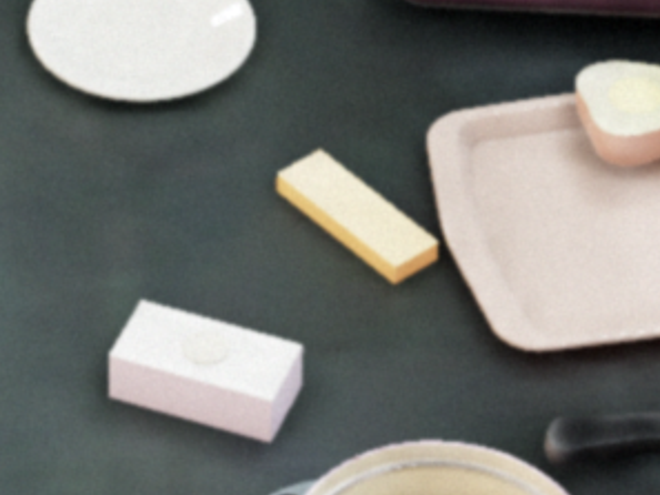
Question: Compute the norm of the vector from the halved toy food located at (634, 100) to the yellow-orange rectangular block located at (396, 251). [metres] Answer in JSON.
Answer: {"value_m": 0.13}

Question: If I'm looking through this camera, how far away is the halved toy food located at (634, 100) (metres)? Answer in JSON.
Answer: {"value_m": 1.95}

Question: Depth reading at the spot at (450, 67) (metres)? Answer in JSON.
Answer: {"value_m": 2.01}

Question: Distance of the toy plate located at (156, 49) relative to the spot at (34, 327) (metres)? Answer in JSON.
Answer: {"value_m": 0.18}

Question: Checking: how far is the yellow-orange rectangular block located at (396, 251) from my camera right now (metres)? Answer in JSON.
Answer: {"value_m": 1.91}

Question: distance from camera to the toy plate located at (156, 49) (metres)? Answer in JSON.
Answer: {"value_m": 2.01}

